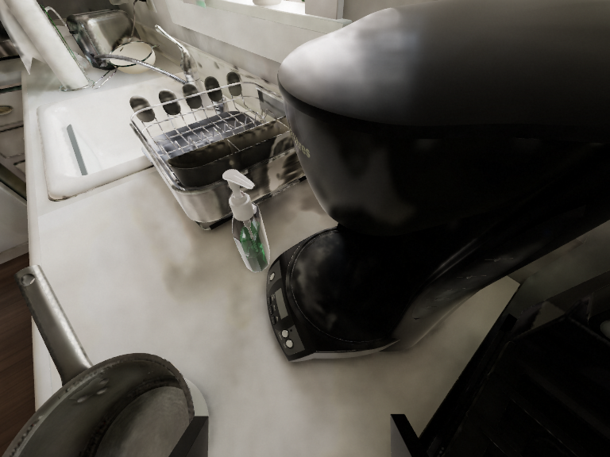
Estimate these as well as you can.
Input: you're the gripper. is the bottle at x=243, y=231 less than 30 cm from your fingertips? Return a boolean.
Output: true
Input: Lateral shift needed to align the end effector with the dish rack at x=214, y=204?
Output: left 14.2 cm
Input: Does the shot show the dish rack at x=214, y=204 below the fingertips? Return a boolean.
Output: false
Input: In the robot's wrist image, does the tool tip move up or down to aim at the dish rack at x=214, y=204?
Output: up
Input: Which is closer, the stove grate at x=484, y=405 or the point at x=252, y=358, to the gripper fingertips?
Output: the point at x=252, y=358
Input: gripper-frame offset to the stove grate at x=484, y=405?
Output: right 19.3 cm, down 8.3 cm, forward 12.4 cm
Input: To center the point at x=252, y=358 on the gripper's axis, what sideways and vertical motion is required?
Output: left 6.7 cm, down 6.4 cm
